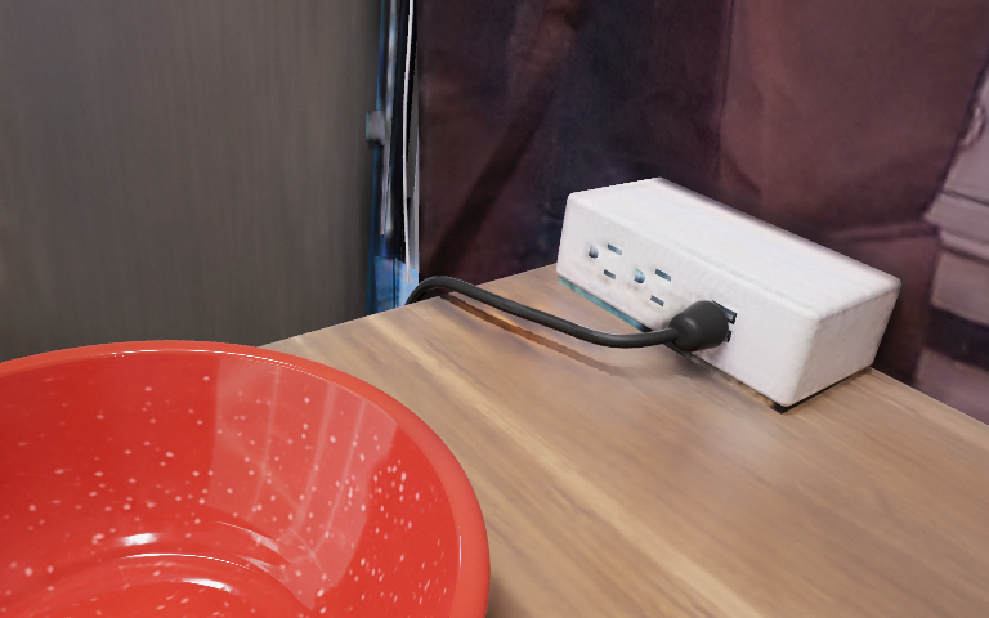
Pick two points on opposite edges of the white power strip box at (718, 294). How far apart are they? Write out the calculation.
True size ≈ 15.3 cm
Opposite edges: (562, 228), (873, 360)
Size in pixels = sqrt((873 - 562)^2 + (360 - 228)^2) = 338 px
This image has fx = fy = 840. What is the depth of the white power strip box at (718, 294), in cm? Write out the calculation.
Distance from the camera = focal length * true size / size in pixels = 840 * 15.3 / 338 = 38.0 cm
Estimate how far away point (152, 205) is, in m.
1.506
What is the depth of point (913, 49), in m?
0.338
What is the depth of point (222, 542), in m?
0.245
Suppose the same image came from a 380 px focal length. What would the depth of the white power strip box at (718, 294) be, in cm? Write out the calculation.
Distance from the camera = focal length * true size / size in pixels = 380 * 15.3 / 338 = 17.2 cm
